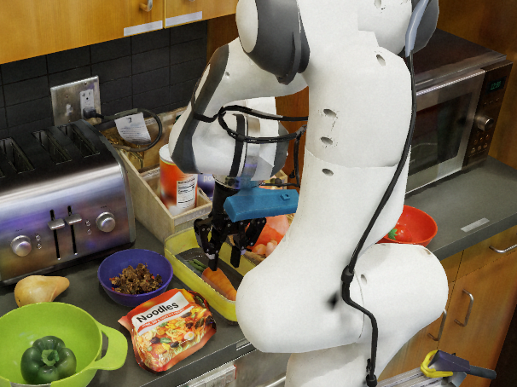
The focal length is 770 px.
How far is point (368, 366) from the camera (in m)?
0.892
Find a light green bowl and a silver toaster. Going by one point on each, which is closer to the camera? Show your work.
Light green bowl: pixel (8, 352), depth ≈ 128.0 cm
Silver toaster: pixel (82, 207), depth ≈ 143.9 cm
Depths: 128.0 < 143.9
Closer to the camera: light green bowl
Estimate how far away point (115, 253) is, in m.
1.483
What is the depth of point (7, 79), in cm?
154.0
